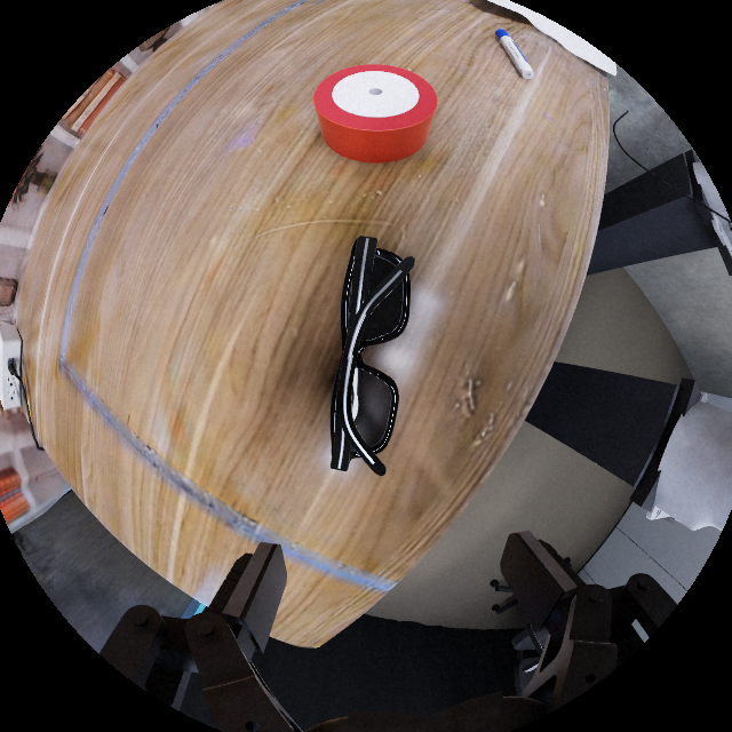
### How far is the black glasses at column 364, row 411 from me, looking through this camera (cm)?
approximately 17.8 cm

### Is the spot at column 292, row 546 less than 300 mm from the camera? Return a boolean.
true

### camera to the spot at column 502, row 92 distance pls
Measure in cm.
approximately 14.4 cm

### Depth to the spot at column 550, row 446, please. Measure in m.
approximately 1.077 m

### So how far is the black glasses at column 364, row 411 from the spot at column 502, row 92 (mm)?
approximately 334 mm

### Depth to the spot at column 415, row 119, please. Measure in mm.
approximately 119 mm

